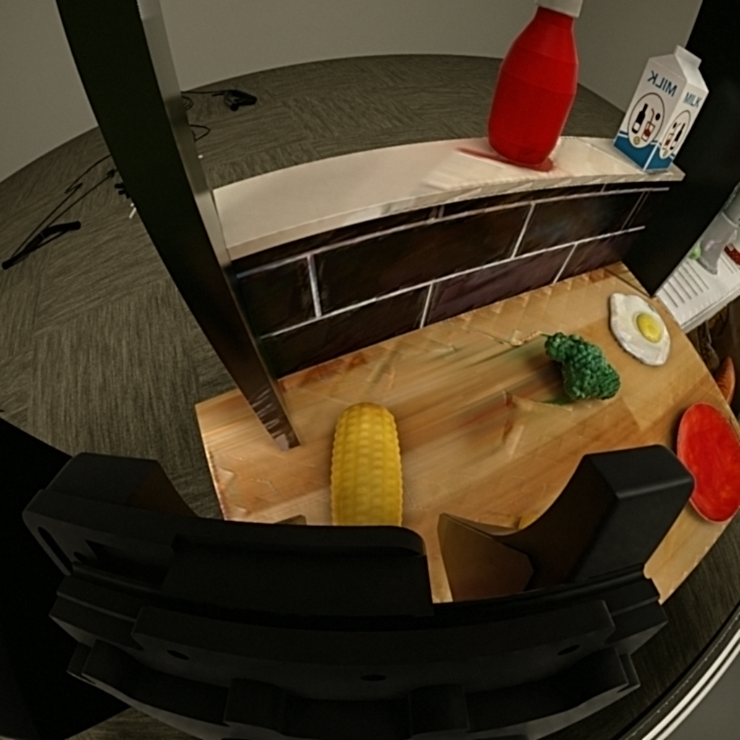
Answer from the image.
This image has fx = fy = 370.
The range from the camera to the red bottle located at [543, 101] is 12.1 cm.
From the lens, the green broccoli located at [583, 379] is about 20.0 cm away.
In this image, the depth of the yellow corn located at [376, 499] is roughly 16.5 cm.
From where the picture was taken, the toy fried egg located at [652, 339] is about 24.3 cm away.
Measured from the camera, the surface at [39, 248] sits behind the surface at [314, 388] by 87.5 cm.
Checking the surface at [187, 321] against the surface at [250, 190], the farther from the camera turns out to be the surface at [187, 321].
